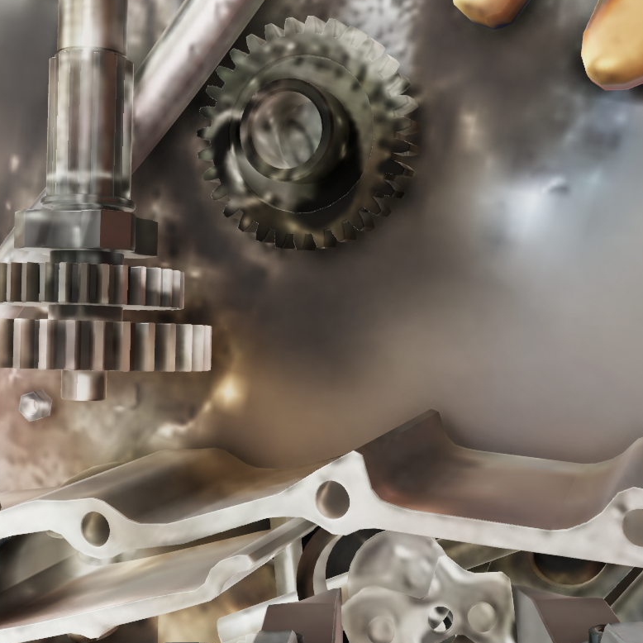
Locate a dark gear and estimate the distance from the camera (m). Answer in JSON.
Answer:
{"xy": [249, 114], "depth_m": 0.260}

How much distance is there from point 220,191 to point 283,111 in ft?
0.083

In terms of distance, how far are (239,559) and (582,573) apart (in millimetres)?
83

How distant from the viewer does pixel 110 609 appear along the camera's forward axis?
23.0 centimetres

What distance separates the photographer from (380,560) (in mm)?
221

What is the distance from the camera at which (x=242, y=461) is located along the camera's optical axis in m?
0.285

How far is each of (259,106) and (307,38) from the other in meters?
0.021

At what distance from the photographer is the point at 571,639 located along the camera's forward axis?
0.169 m

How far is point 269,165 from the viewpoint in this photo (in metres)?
0.259

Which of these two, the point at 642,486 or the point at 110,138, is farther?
the point at 110,138

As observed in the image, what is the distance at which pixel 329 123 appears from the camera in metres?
0.253

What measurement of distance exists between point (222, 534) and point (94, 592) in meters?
0.038

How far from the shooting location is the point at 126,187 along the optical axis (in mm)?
265

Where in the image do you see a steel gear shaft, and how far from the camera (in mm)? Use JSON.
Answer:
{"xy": [82, 210], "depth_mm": 253}

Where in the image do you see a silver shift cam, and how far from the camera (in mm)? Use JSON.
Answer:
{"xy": [383, 634], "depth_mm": 214}

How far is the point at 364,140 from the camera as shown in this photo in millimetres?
264

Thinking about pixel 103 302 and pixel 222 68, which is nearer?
pixel 103 302

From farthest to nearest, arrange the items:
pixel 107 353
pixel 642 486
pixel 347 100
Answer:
1. pixel 347 100
2. pixel 107 353
3. pixel 642 486

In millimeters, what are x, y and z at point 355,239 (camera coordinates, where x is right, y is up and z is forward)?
(8, 20, 270)

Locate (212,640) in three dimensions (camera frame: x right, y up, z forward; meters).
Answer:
(-0.028, -0.082, 0.276)
